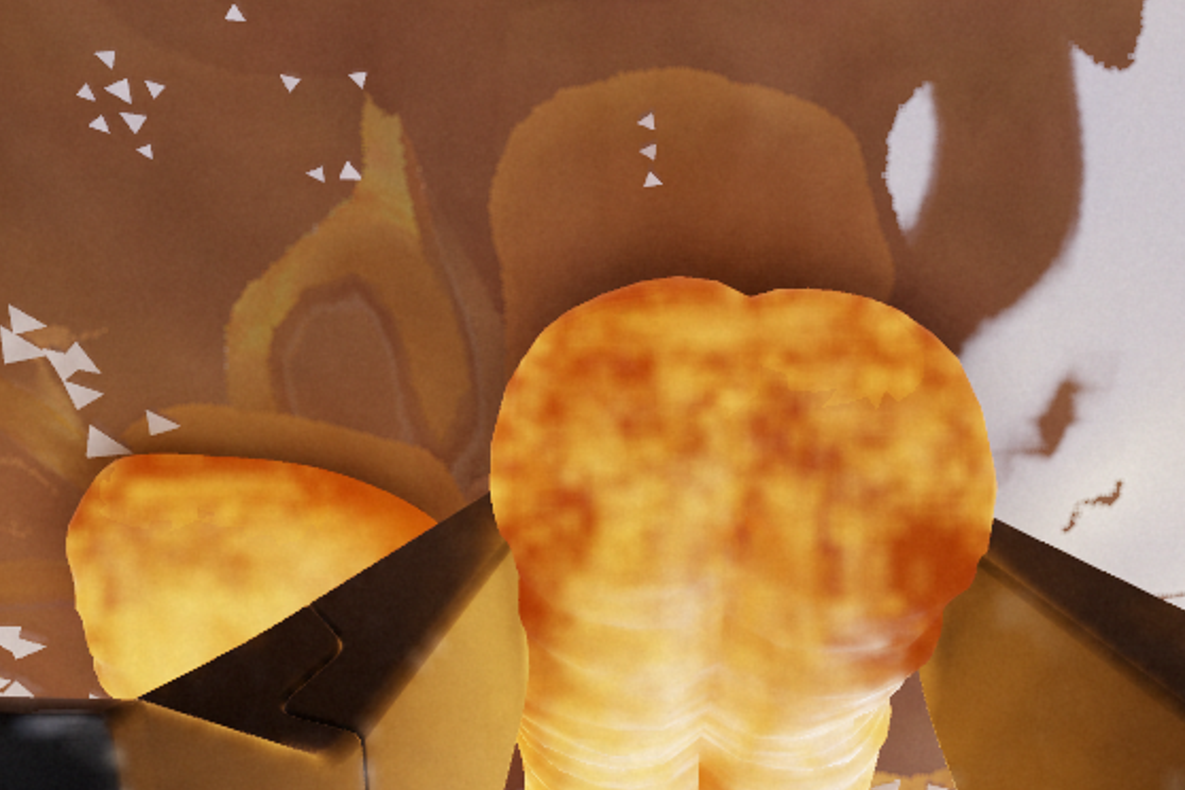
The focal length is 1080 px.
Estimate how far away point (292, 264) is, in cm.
10.5
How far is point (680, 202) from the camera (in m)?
0.100
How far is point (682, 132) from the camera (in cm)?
9.5
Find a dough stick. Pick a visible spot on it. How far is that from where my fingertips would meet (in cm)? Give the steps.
Where the fingertips would meet: pixel (716, 543), depth ≈ 11.0 cm
Dough stick: pixel (765, 612), depth ≈ 8.7 cm
Ahead = object depth - fingertip depth = 8.7 - 11.0 = -2.3 cm
Right of the fingertips ≈ 0.2 cm
Down from the fingertips ≈ 0.2 cm
Straight-line distance = sqrt(ahead^2 + right^2 + down^2) = sqrt((-2.3)^2 + 0.2^2 + 0.2^2) = 2.3 cm
